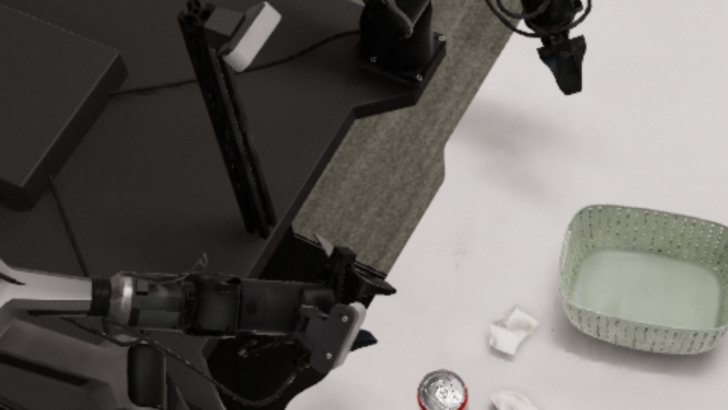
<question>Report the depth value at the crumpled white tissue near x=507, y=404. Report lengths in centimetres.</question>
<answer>173 centimeters</answer>
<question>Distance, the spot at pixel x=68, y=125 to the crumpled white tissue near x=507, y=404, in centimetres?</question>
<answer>69 centimeters</answer>
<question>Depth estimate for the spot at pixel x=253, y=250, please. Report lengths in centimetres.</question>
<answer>188 centimeters</answer>
